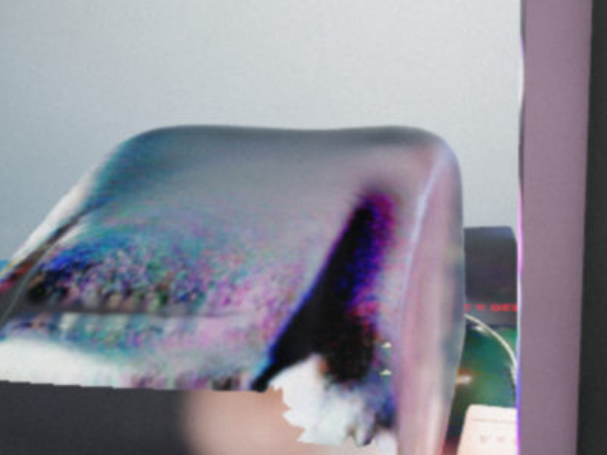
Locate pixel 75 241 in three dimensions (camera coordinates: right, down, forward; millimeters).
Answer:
(-114, 7, 341)

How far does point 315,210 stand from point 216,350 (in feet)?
0.282

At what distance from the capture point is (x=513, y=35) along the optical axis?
2.160m

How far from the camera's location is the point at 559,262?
0.170 m

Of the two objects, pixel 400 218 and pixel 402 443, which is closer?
pixel 402 443

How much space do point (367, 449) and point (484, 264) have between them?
422 mm

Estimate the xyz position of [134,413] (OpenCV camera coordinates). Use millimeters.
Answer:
(-66, 74, 269)

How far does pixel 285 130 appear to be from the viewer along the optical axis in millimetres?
460

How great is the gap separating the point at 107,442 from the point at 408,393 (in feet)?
0.404

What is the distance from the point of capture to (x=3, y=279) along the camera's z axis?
0.351 metres

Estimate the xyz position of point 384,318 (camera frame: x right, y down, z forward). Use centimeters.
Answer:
(3.4, 3.8, 27.3)

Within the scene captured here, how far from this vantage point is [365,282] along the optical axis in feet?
0.945

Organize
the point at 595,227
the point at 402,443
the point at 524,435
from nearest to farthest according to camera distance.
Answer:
the point at 595,227
the point at 524,435
the point at 402,443

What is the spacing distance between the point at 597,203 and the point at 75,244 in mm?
258

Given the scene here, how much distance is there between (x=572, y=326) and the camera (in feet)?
0.571

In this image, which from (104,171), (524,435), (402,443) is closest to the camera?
(524,435)

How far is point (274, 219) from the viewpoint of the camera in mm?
320

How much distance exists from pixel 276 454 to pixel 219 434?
0.077ft

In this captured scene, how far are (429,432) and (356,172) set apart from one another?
0.138 meters

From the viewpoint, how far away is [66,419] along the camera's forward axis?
0.909 ft

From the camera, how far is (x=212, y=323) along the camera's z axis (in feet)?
0.933

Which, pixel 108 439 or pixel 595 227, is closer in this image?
pixel 595 227

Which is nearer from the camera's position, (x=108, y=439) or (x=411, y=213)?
(x=108, y=439)
